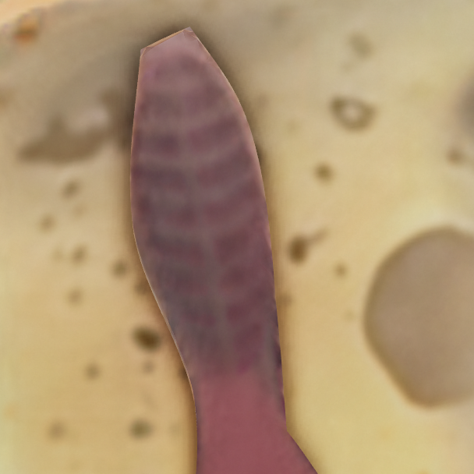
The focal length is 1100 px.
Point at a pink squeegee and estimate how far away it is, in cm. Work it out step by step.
Position in the image: (189, 224)
Opposite edges: (144, 270), (271, 246)
Span in pixels = √((271 - 144)² + (270 - 246)²) = 129 px
Real span ≈ 3.1 cm
Depth = focal length × real span / span in pixels = 1100 × 3.1 / 129 = 26.4 cm
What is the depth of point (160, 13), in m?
0.28
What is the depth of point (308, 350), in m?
0.28
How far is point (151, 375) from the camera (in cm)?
27.2
